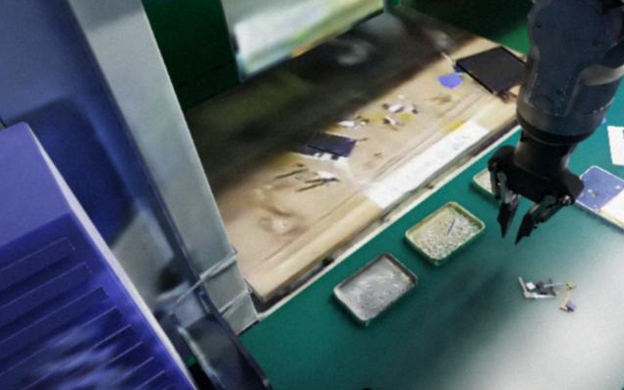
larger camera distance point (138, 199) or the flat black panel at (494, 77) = the flat black panel at (494, 77)
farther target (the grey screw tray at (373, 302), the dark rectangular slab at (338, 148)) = the dark rectangular slab
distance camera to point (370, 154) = 715 millimetres
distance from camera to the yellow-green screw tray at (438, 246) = 632 millimetres
